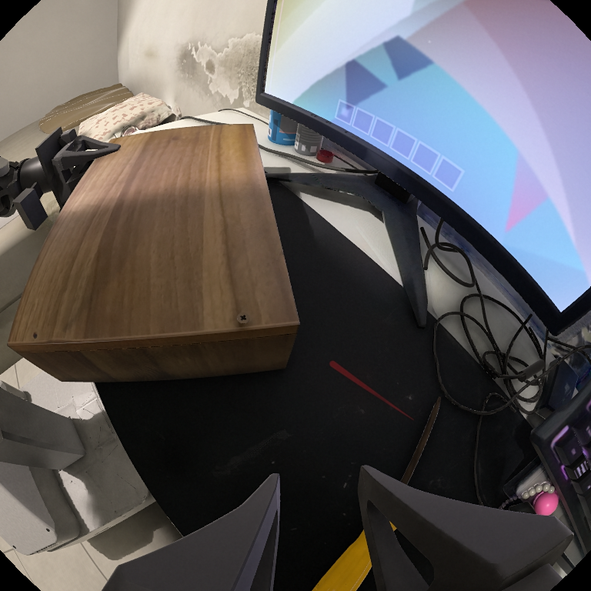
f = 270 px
What's the distance from my viewpoint to the bead string at <525, 493> (metres)? Reply in plain English. -> The depth of the bead string at <525, 493> is 0.125 m.
Is the brown wooden box at <151, 241> nearer to the camera than the black cord at <327, 166>, or the other way round? Reply in plain English. -> The nearer to the camera, of the black cord at <327, 166> and the brown wooden box at <151, 241>, is the brown wooden box.
If I'm looking through this camera, how far away is the spot at pixel <208, 428> (metres)? Reply in plain English. -> The estimated depth of the spot at pixel <208, 428> from the camera is 0.177 m.
In terms of distance from the camera, does the spot at pixel <316, 356> exceed the brown wooden board at <266, 352>? Return a boolean. -> true
Distance of the brown wooden box at <151, 241> relative to the brown wooden board at <266, 352> (metres)? Reply in plain English. -> The 3D distance between the brown wooden board at <266, 352> and the brown wooden box at <151, 241> comes to 0.114 m.
